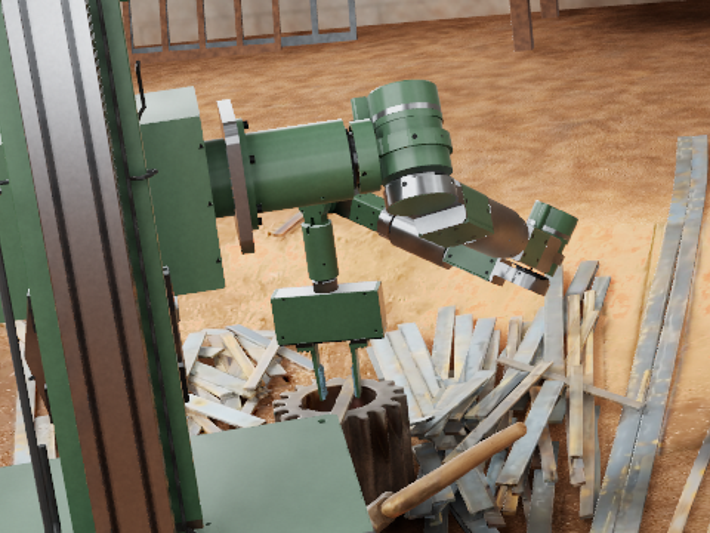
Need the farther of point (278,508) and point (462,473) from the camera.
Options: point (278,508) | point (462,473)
point (462,473)
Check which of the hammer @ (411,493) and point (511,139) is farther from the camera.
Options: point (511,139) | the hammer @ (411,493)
point (511,139)
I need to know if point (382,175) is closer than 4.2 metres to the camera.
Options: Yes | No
Yes
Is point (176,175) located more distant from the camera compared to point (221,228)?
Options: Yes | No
No
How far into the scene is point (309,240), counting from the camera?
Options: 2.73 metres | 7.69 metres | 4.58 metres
2.73 metres
